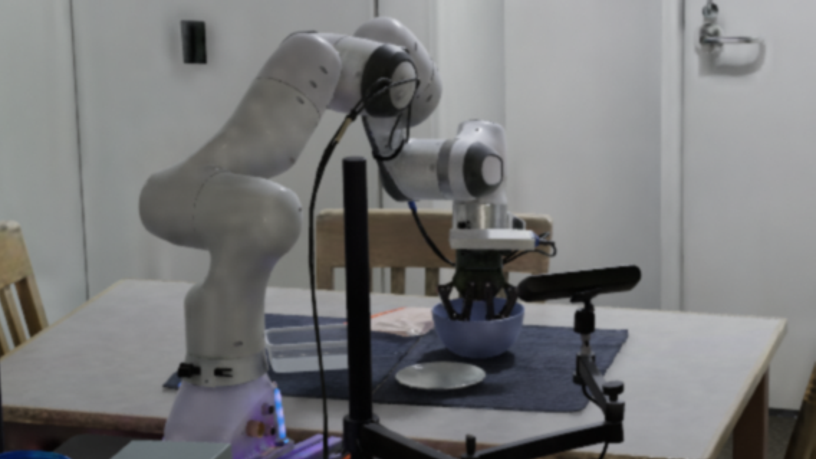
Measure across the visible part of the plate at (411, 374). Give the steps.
Real size ≈ 13.8 cm
Edge pixels: (396, 375), (485, 375)
Size in pixels = 485 − 396 = 89 px
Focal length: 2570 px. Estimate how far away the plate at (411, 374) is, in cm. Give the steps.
Distance from the camera = focal length × real size / size in pixels = 2570 × 13.8 / 89 = 398.5 cm
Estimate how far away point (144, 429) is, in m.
3.874
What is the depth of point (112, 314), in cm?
442.6
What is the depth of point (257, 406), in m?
3.518
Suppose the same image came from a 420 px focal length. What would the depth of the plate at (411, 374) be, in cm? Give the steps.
Distance from the camera = focal length × real size / size in pixels = 420 × 13.8 / 89 = 65.1 cm
